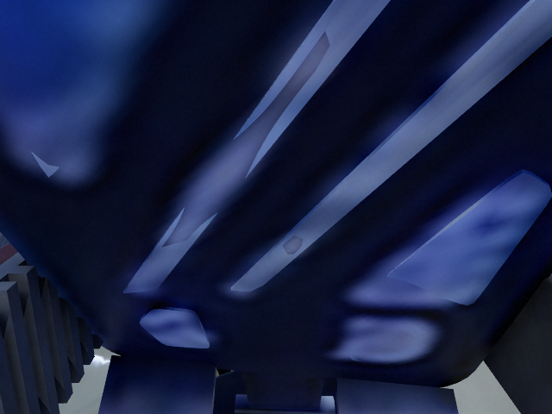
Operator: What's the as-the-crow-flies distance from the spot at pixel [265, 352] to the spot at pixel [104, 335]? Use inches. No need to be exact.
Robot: Straight line: 1 in.
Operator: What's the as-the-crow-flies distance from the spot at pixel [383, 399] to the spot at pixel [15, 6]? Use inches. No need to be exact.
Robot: Straight line: 3 in.
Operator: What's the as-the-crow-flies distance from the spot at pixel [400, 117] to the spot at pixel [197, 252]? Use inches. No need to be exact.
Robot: Straight line: 1 in.
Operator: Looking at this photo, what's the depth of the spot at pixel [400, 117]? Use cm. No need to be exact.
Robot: It's roughly 4 cm from the lens.
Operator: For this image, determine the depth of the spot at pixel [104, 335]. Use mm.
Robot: 71 mm.
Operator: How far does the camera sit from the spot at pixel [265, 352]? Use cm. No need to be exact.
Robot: 7 cm, roughly.
